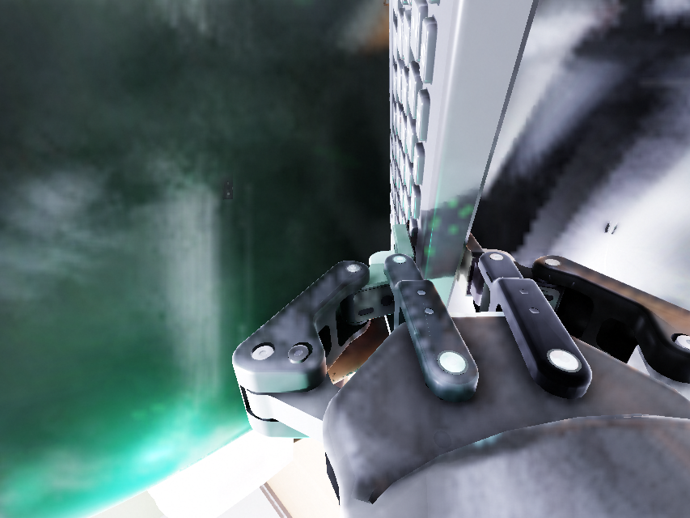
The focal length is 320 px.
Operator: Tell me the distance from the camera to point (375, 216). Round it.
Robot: The picture puts point (375, 216) at a depth of 39cm.
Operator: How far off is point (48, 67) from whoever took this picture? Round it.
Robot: Along the camera's viewing axis, point (48, 67) is 20cm out.
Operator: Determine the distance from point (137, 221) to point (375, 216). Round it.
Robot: In the real scene, point (137, 221) and point (375, 216) are separated by 24cm, point to point.
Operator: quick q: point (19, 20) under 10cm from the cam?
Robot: no
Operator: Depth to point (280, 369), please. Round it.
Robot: Point (280, 369) is at a depth of 8cm.
